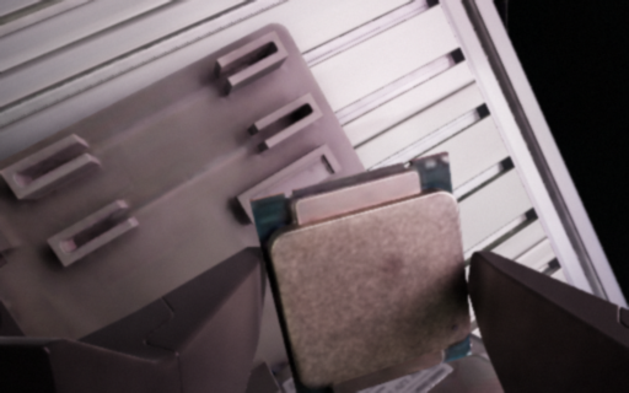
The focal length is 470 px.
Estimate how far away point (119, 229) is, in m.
0.219
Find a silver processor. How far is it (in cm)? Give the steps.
Position in the image: (365, 302)
Opposite edges: (274, 302), (464, 256)
Size in the image = √((464 − 274)² + (302 − 256)²) = 195 px
Real size ≈ 4.4 cm
Depth = focal length × real size ÷ size in the image = 470 × 4.4 ÷ 195 = 10.6 cm
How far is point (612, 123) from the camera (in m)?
1.394
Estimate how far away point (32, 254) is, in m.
0.231
